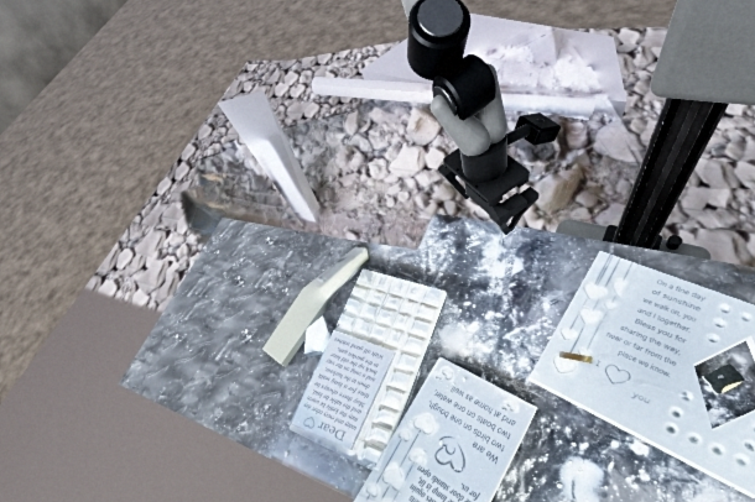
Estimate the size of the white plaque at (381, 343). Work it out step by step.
Physical span ≈ 29.8 cm
Opposite edges: (332, 449), (411, 282)
Span in the image = √((411 − 332)² + (449 − 282)²) = 185 px
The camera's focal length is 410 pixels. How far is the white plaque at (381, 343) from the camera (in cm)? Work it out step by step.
Depth = focal length × physical span / span in the image = 410 × 29.8 / 185 = 66.0 cm
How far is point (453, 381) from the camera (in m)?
0.616
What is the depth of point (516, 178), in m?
0.514
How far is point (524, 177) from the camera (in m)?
0.512
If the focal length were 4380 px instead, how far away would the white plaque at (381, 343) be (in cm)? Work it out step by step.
Depth = focal length × physical span / span in the image = 4380 × 29.8 / 185 = 705.5 cm
